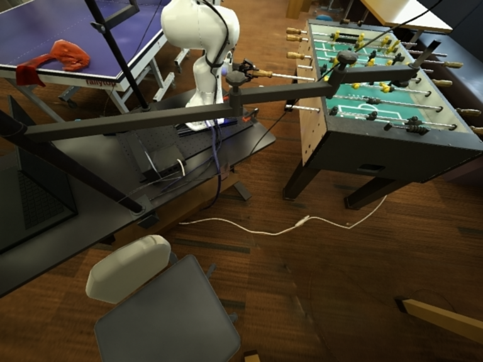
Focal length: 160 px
Prompt: How wide must the gripper open to fit around the small computer seen at (163, 161)?
Response: 112 mm.

Prompt: Distance from camera: which is greater, the rod seen at (387, 90) or the foosball rod seen at (358, 39)?
Response: The foosball rod.

Prompt: please estimate depth for the small computer seen at (163, 161)
Response: 662 mm.

Prompt: Estimate the camera's range to the dark grey box seen at (139, 152).
Response: 602 mm.

